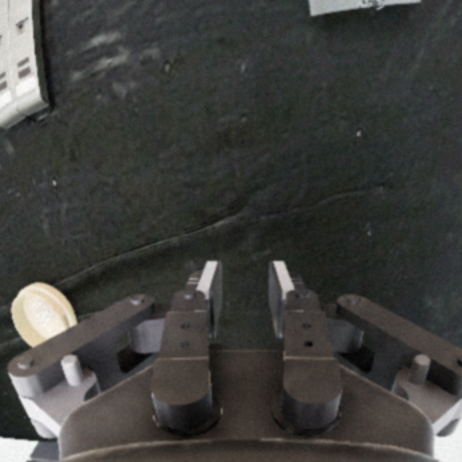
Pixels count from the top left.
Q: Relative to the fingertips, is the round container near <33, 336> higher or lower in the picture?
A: Lower
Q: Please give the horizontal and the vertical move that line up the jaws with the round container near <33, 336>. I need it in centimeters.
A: 23.7 to the left and 12.0 down
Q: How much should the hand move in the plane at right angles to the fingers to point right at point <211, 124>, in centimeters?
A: 2.8 to the left and 8.7 up
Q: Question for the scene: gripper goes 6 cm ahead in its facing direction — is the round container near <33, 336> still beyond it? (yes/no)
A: Yes
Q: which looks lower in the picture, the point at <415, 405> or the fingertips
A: The point at <415, 405>
